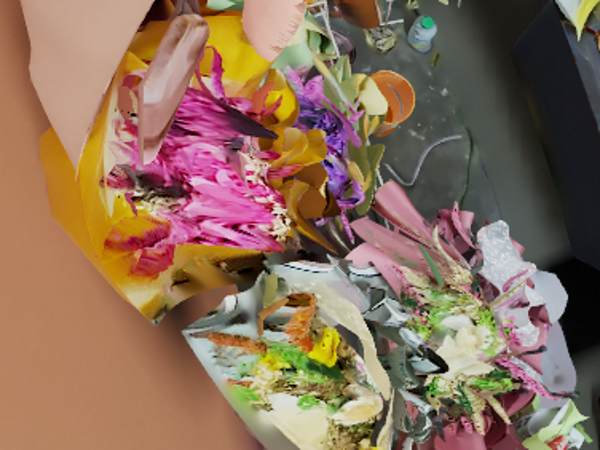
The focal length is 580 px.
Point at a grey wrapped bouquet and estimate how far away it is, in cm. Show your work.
Pixel: (340, 438)
Endpoints: (261, 444), (411, 314)
Size in pixels = √((411 − 261)² + (444 − 314)²) = 198 px
Physical size ≈ 23.8 cm
Depth = focal length × physical size / size in pixels = 580 × 23.8 / 198 = 69.7 cm
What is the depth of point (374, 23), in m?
1.301
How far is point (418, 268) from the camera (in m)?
0.940
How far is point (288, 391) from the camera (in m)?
0.651
